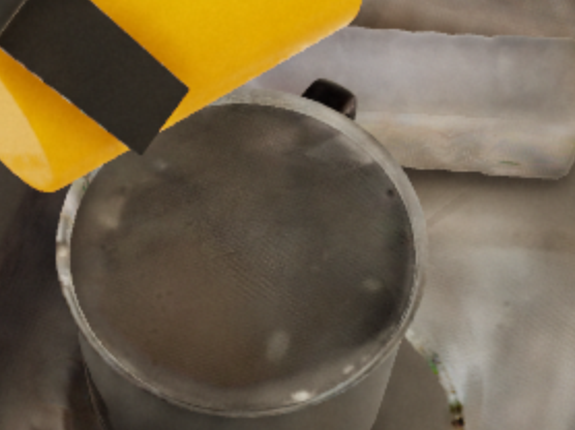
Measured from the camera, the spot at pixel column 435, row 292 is 0.719 m away.
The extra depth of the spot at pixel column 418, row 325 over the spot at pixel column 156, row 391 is 0.166 m.
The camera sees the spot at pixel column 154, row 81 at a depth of 0.388 m.
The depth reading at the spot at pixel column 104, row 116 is 0.381 m.
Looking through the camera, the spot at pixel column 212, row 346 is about 0.558 m away.
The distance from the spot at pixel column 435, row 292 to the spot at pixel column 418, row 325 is 0.020 m.
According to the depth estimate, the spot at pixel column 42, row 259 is 0.710 m from the camera.
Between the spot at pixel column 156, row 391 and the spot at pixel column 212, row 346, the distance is 0.029 m.
